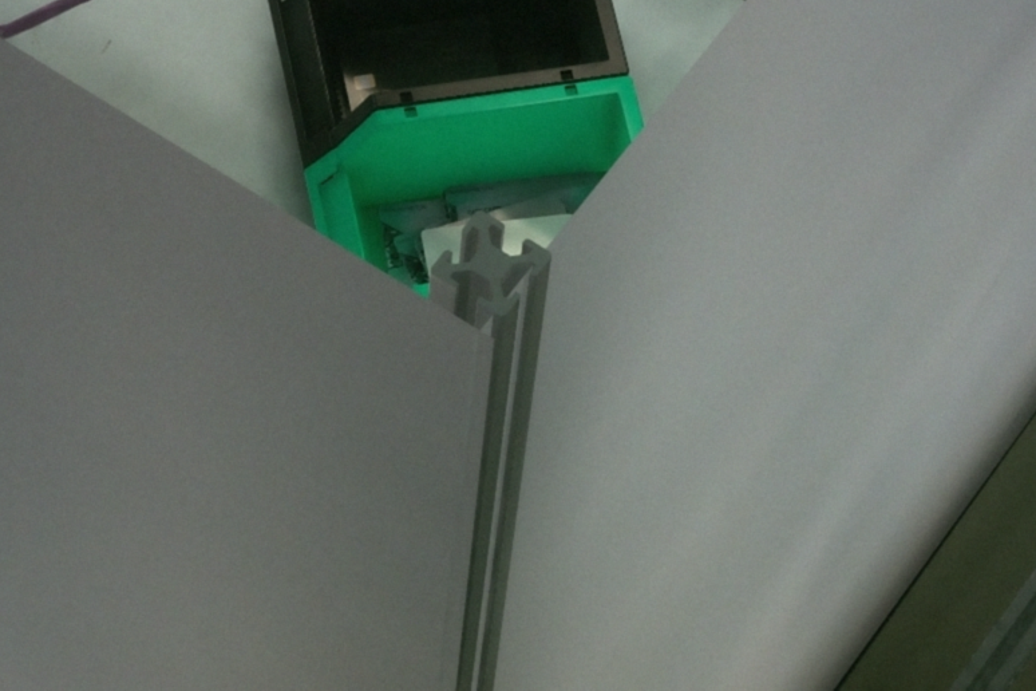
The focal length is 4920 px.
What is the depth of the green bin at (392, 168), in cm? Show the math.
Real size ≈ 18.9 cm
Opposite edges: (314, 222), (632, 82)
Size in the image = sqrt((632 - 314)^2 + (222 - 82)^2) = 347 px
Depth = focal length * real size / size in the image = 4920 * 18.9 / 347 = 268.0 cm
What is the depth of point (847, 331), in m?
2.16
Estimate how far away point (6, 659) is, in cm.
208.9
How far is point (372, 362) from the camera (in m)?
1.67
